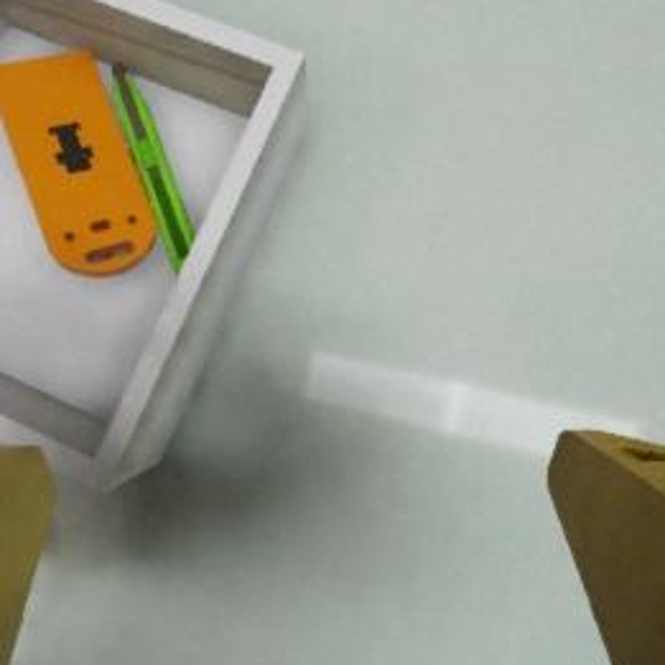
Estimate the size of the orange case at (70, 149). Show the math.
True size ≈ 10.2 cm
Endpoints: (38, 59), (116, 274)
Size in pixels = sqrt((116 - 38)^2 + (274 - 59)^2) = 229 px
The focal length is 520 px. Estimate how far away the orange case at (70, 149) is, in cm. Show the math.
Depth = focal length * true size / size in pixels = 520 * 10.2 / 229 = 23.2 cm
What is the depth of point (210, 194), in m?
0.233
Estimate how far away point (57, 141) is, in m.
0.220
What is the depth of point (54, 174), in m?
0.217
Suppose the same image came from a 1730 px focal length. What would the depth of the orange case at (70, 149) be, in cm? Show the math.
Depth = focal length * true size / size in pixels = 1730 * 10.2 / 229 = 77.1 cm
